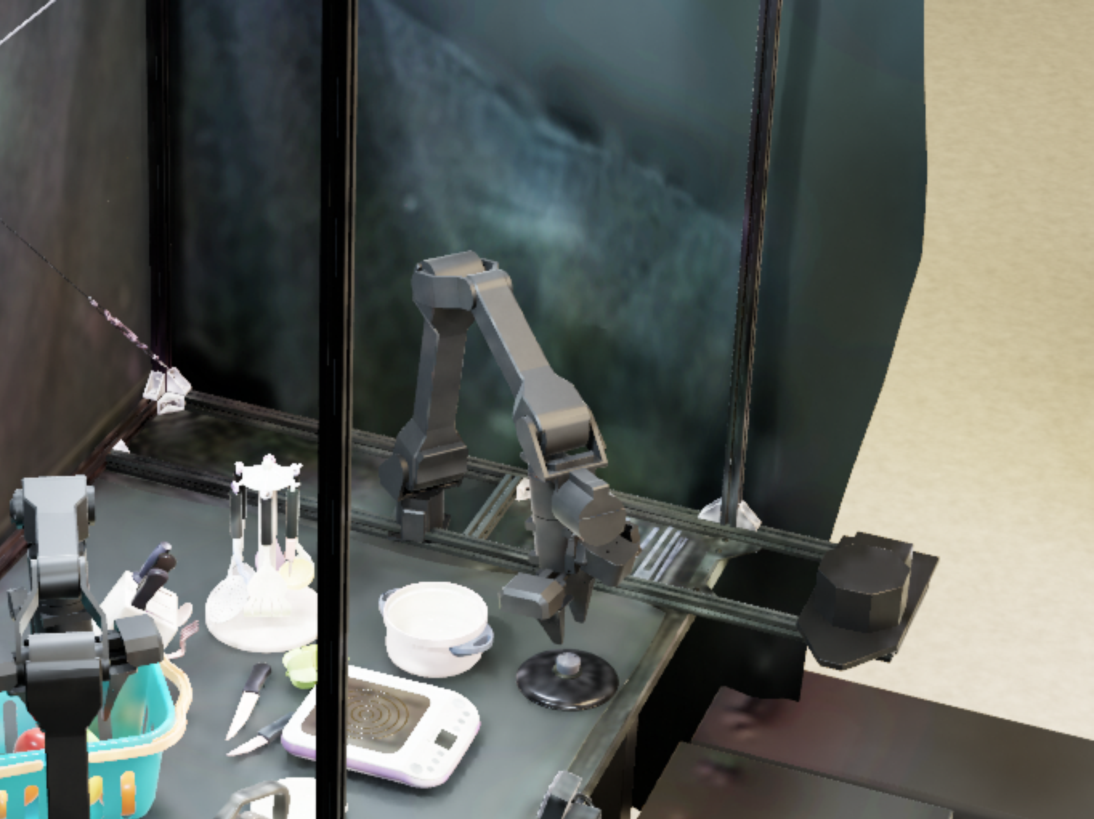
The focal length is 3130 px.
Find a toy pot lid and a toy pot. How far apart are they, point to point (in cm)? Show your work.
Toy pot lid: pixel (591, 685), depth ≈ 343.4 cm
Toy pot: pixel (424, 641), depth ≈ 342.1 cm
Difference across the image ≈ 18.9 cm
Depth difference = 343.4 − 342.1 = 1.3 cm
Straight-line distance = √(difference across the image² + depth difference²) = √(18.9² + 1.3²) = 18.9 cm
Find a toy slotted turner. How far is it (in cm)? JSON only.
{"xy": [262, 582], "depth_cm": 346.4}
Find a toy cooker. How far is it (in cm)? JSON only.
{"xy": [440, 725], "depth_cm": 333.2}
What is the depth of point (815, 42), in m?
3.424
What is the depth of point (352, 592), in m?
3.597
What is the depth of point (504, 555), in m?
3.642
